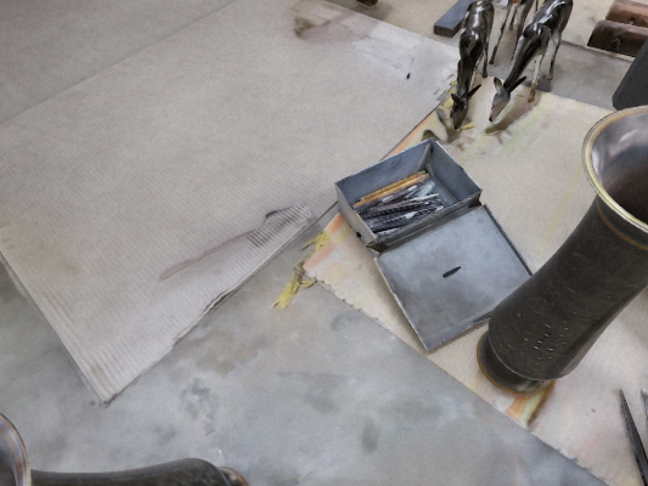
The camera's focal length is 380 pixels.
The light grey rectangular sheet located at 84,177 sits seventy-six centimetres from the camera.
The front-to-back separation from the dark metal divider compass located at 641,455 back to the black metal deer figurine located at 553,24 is twenty-two centimetres.
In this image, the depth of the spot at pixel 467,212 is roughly fifty-five centimetres.
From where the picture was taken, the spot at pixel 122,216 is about sixty-nine centimetres away.
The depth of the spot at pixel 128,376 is fifty-three centimetres.
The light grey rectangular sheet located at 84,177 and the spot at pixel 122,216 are fifteen centimetres apart.
